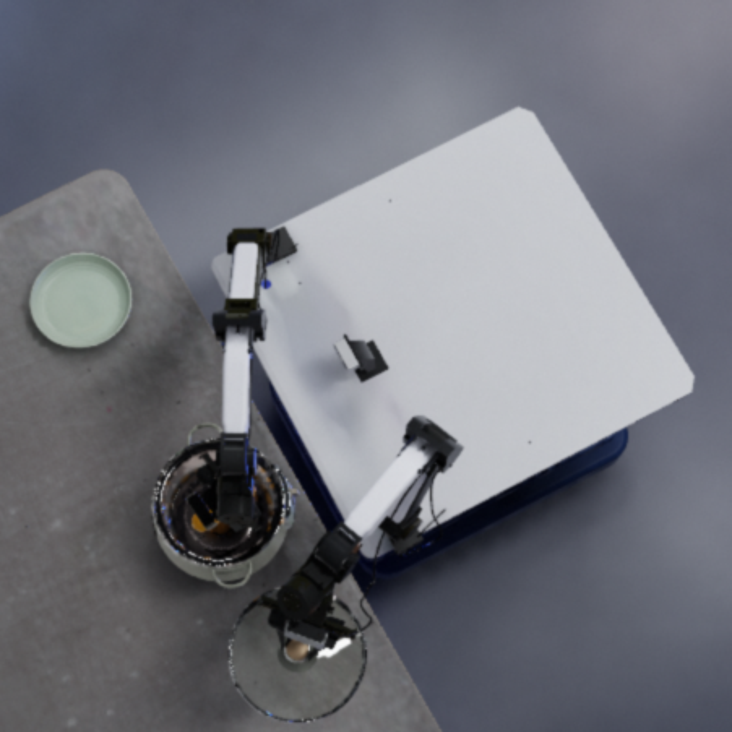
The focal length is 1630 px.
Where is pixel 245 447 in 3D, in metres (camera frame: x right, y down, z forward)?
(-0.201, 0.136, 2.723)

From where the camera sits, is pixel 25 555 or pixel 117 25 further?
pixel 117 25

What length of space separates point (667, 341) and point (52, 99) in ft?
5.91

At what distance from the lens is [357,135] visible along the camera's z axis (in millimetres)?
4122

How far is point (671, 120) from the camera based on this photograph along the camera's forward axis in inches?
163.94

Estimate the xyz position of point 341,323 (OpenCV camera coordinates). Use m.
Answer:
(-0.047, -0.081, 3.147)

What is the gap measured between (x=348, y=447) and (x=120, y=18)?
165.2cm

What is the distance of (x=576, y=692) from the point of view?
3701 millimetres

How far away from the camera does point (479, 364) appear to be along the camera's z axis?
3.12m

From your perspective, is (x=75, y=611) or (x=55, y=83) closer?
(x=75, y=611)

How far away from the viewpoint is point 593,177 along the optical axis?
13.475ft

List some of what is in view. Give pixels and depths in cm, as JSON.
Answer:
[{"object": "green plate", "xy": [83, 309], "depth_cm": 314.7}]

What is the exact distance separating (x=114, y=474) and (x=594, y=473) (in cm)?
124.0

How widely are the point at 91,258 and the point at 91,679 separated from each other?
812mm

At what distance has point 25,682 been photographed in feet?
9.59

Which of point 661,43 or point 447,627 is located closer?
point 447,627

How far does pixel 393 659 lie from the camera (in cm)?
295.9

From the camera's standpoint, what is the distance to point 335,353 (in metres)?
3.13
